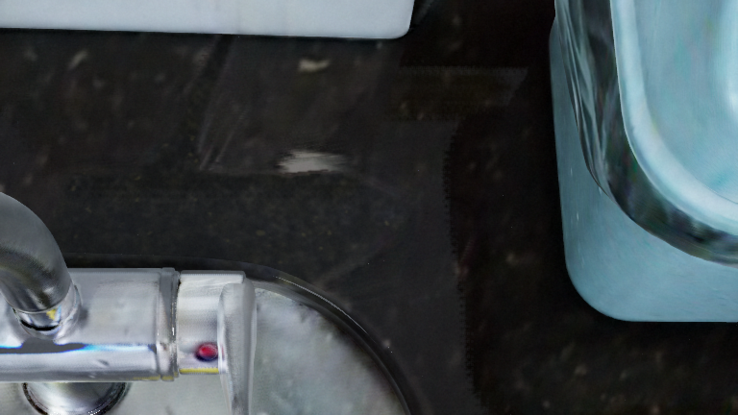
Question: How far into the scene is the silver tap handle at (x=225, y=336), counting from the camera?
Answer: 0.553 m

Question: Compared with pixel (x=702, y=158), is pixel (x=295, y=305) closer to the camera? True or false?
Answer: false

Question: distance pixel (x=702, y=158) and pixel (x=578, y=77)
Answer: 0.079 m

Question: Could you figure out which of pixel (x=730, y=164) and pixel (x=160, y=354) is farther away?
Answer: pixel (x=160, y=354)

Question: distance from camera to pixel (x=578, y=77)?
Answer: 0.541 m

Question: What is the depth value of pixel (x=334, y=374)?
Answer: 0.663 m

